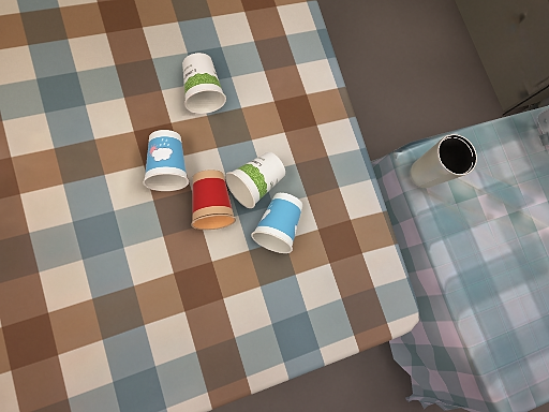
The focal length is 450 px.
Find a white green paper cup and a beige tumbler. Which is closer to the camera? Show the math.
White green paper cup: at (206, 97), depth ≈ 80.6 cm
Beige tumbler: at (446, 161), depth ≈ 91.6 cm
Comparison: 80.6 < 91.6
Answer: white green paper cup
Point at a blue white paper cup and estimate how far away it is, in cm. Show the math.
Position in the image: (287, 207)
Endpoints: (268, 248), (297, 198)
Size in the image = √((297 - 268)² + (248 - 198)²) = 58 px
True size ≈ 10.1 cm
Depth = focal length · true size / size in the image = 450 · 10.1 / 58 = 78.4 cm
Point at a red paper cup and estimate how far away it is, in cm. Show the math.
Position in the image: (210, 194)
Endpoints: (213, 169), (213, 229)
Size in the image = 229 - 169 = 60 px
True size ≈ 10.2 cm
Depth = focal length · true size / size in the image = 450 · 10.2 / 60 = 76.5 cm
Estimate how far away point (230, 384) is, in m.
0.706
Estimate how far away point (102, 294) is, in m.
0.698
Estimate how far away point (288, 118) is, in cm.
83.2
